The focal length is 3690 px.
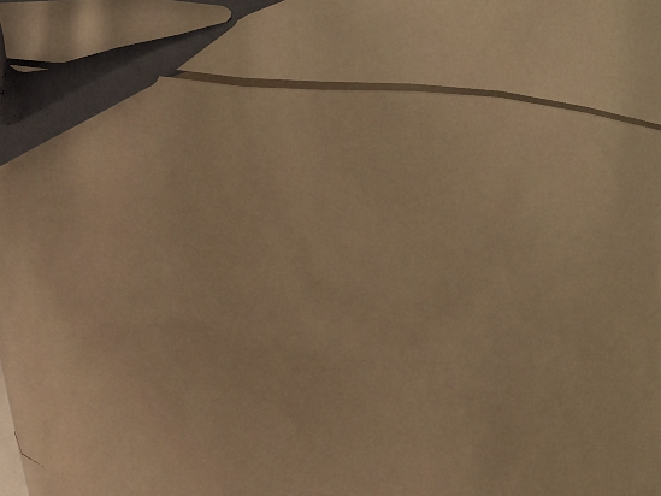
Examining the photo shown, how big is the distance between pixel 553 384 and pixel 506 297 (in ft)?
0.096

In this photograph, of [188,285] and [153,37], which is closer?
[153,37]

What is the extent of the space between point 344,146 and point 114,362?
0.308 feet

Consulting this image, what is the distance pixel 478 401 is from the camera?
76.6 centimetres

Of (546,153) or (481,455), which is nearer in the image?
(546,153)

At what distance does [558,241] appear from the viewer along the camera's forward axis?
719 mm

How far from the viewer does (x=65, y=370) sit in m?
0.776

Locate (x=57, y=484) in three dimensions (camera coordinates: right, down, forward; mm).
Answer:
(-61, 52, 818)

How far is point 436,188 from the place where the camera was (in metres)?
0.712

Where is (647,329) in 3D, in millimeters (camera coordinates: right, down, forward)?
(63, 16, 731)

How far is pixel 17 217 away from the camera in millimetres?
735

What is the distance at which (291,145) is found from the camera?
0.704 meters

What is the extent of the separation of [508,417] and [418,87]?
0.082 m

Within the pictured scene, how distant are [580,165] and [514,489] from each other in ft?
0.371

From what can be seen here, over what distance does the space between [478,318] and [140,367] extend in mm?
78

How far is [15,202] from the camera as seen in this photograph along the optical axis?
731mm

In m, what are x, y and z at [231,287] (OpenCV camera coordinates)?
(-0.020, 0.008, 0.737)

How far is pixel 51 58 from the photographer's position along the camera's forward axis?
69.9cm

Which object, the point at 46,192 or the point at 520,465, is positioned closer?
the point at 46,192

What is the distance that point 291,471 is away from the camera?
0.799 meters

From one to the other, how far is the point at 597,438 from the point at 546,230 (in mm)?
66
